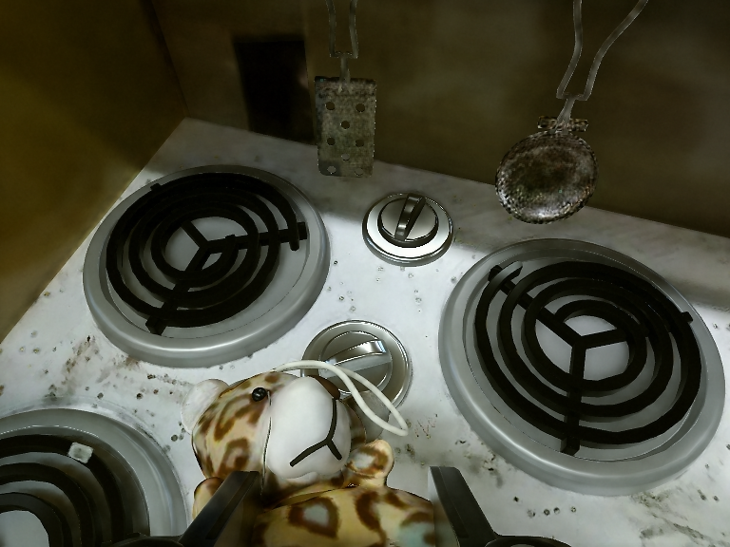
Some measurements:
(1) Roughly how much farther back than the stove knob @ [410, 228] is the surface at [390, 171]? [millimeters] Number only.
Solution: 45
(2) What depth does the camera see the surface at [316, 508] at? [millimeters] Number only.
Solution: 101
(3) Tell me the distance from the viewpoint to the leopard print toy @ [335, 500]. [millimeters] Number only.
Solution: 103
(4) How far off is the hanging utensil @ [558, 160] from whoever took this picture? [millimeters] Number only.
Solution: 231
(5) How far into the scene is the surface at [526, 202], counting from the camera? [millimeters] Number only.
Solution: 243
(6) From the camera, how far is the surface at [220, 302]? [millimeters] Number only.
Solution: 271
(7) Need depth of the surface at [360, 12] from the camera. [millimeters] Number only.
Solution: 263
(8) the depth at the surface at [306, 358]? [millimeters] Number only.
Solution: 252
